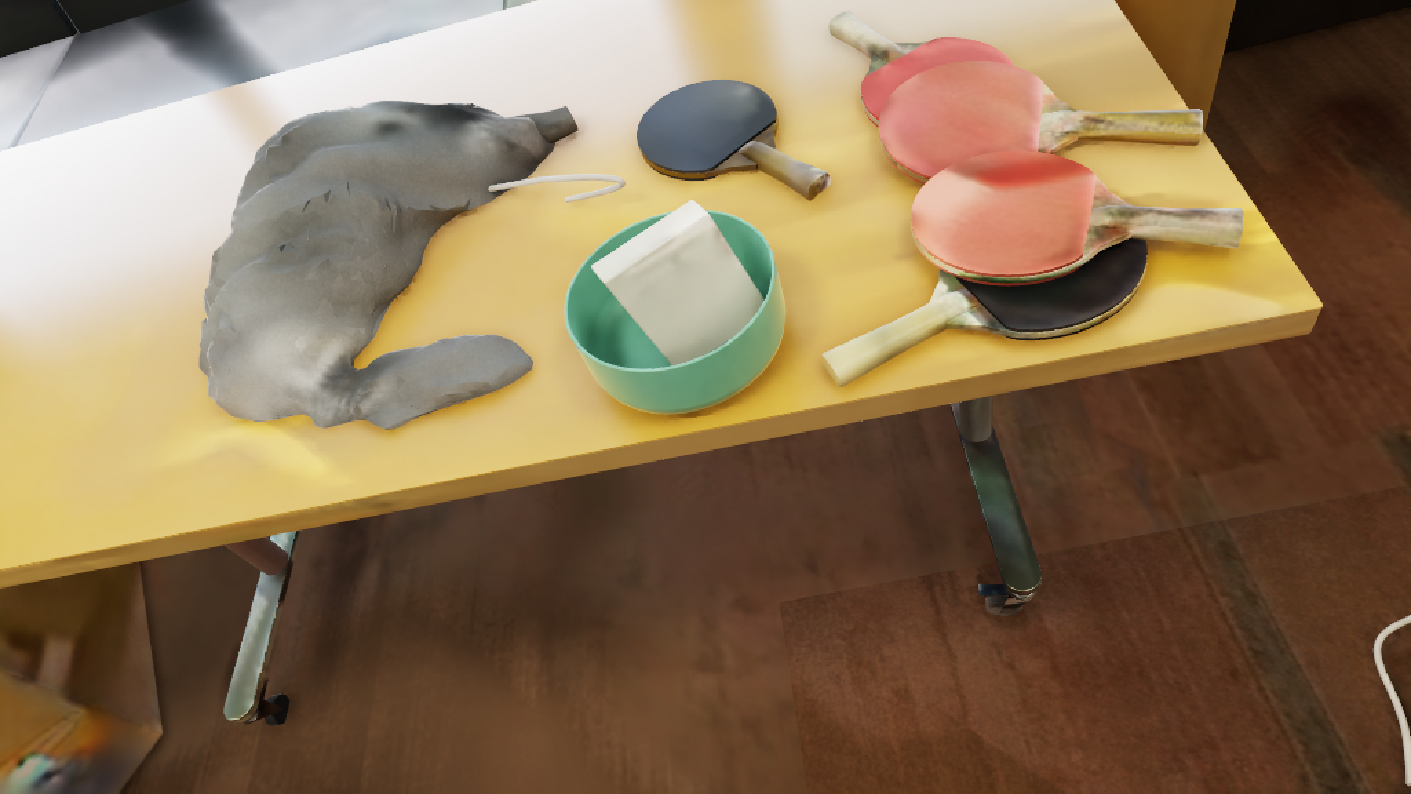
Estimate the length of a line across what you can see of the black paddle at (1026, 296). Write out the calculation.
True size ≈ 21.7 cm
Opposite edges: (861, 335), (1144, 270)
Size in pixels = √((1144 - 861)² + (335 - 270)²) = 290 px
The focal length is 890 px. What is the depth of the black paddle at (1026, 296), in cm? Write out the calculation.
Distance = focal length × true size / size in pixels = 890 × 21.7 / 290 = 66.6 cm
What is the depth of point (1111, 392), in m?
1.500
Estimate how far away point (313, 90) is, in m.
1.195
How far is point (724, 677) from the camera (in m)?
1.365
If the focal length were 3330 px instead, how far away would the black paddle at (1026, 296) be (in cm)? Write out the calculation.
Distance = focal length × true size / size in pixels = 3330 × 21.7 / 290 = 249.2 cm
